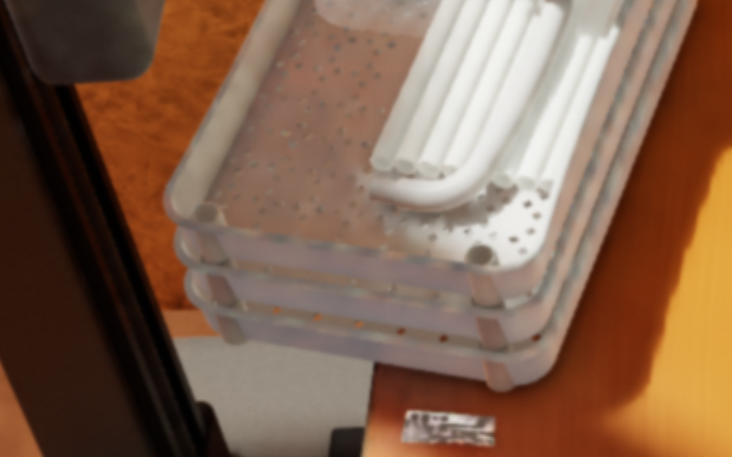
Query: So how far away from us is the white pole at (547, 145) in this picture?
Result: 2.2 meters
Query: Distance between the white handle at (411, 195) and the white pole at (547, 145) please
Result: 0.1 meters
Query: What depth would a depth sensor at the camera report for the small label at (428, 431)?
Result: 2.2 meters
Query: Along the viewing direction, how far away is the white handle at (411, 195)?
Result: 2.2 meters
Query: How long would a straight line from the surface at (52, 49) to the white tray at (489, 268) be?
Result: 0.4 meters
